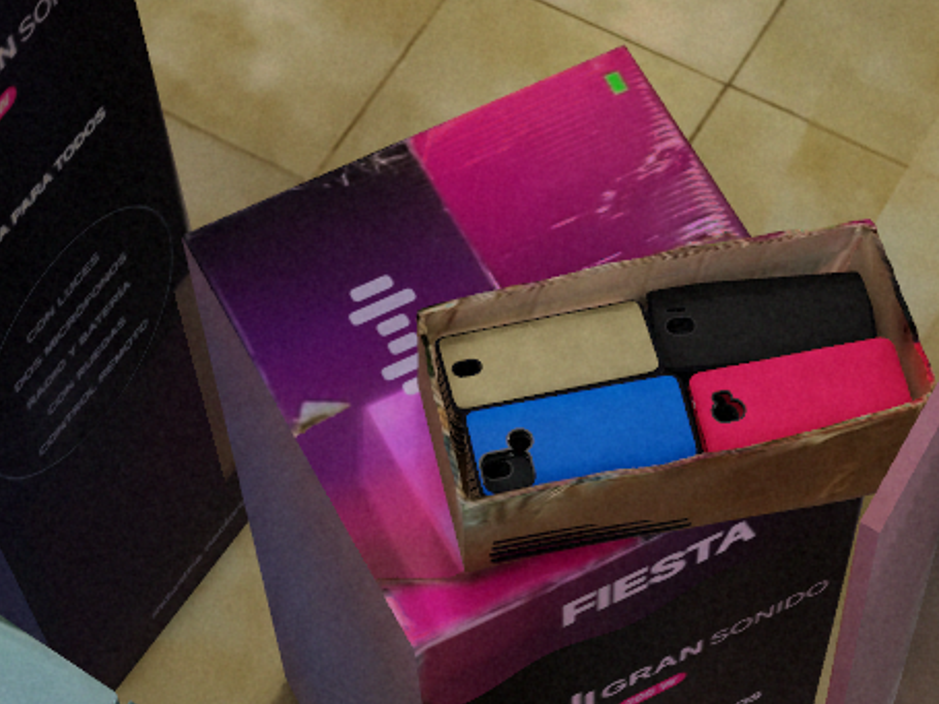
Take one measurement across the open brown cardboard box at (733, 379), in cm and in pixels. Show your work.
Actual size: about 36.7 cm
Edges: (431, 437), (920, 344)
Size in pixels = sqrt((920 - 431)^2 + (437 - 344)^2) = 498 px
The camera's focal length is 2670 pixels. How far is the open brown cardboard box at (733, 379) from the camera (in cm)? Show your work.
Depth = focal length * actual size / size in pixels = 2670 * 36.7 / 498 = 196.8 cm
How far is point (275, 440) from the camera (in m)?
2.210
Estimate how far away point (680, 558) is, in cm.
208.8
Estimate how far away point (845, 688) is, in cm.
149.0
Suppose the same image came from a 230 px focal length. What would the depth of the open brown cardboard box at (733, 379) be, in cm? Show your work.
Depth = focal length * actual size / size in pixels = 230 * 36.7 / 498 = 16.9 cm
